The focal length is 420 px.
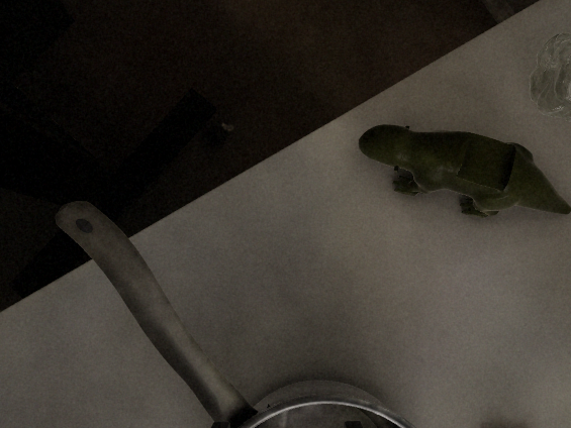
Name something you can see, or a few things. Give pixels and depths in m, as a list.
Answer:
- green dinosaur (462, 156): 0.274 m

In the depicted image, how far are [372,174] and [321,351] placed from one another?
0.144 m

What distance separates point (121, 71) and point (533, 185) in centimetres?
111.7

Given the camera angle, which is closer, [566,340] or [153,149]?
[566,340]

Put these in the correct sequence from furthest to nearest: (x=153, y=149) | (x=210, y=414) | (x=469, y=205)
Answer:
1. (x=153, y=149)
2. (x=469, y=205)
3. (x=210, y=414)

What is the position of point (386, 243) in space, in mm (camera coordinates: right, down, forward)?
(79, 23, 328)

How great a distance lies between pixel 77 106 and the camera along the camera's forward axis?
1.132 meters

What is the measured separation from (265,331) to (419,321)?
118mm

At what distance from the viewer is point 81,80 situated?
3.751 feet

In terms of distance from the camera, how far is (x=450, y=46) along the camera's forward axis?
3.779ft

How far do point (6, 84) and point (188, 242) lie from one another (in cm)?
86.7

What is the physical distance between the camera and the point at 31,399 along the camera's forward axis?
312 millimetres

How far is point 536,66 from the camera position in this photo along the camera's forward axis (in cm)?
34.9

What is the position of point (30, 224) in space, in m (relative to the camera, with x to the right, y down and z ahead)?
(-0.649, 0.028, 1.085)

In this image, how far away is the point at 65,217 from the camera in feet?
0.747

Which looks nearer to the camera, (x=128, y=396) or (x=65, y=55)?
(x=128, y=396)

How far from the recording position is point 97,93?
1137 mm

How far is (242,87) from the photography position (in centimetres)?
113.8
